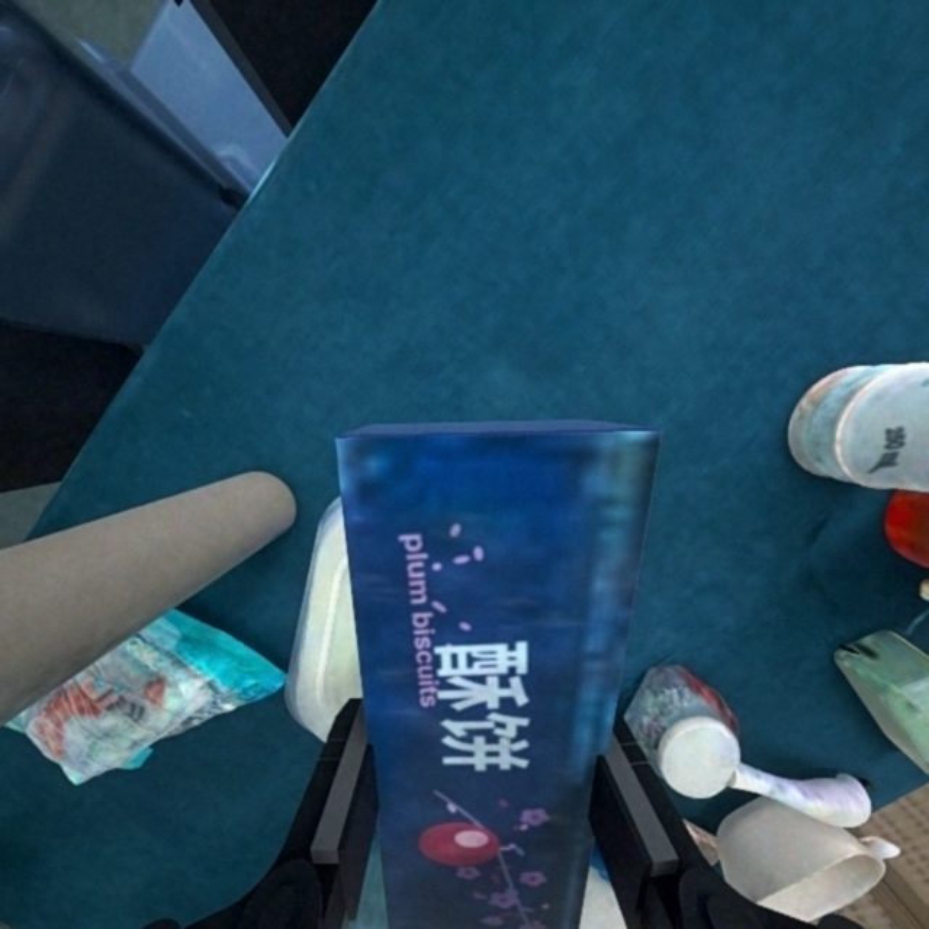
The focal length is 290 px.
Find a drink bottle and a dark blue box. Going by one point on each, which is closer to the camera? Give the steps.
Drink bottle: pixel (135, 563), depth ≈ 11.8 cm
Dark blue box: pixel (463, 595), depth ≈ 5.9 cm
Depths: 5.9 < 11.8
Answer: dark blue box
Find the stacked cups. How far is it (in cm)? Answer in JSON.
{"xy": [799, 415], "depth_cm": 19.2}
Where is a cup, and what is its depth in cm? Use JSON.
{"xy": [829, 405], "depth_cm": 17.8}
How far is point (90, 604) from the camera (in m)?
0.103
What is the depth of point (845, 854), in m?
0.205
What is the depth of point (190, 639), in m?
0.228
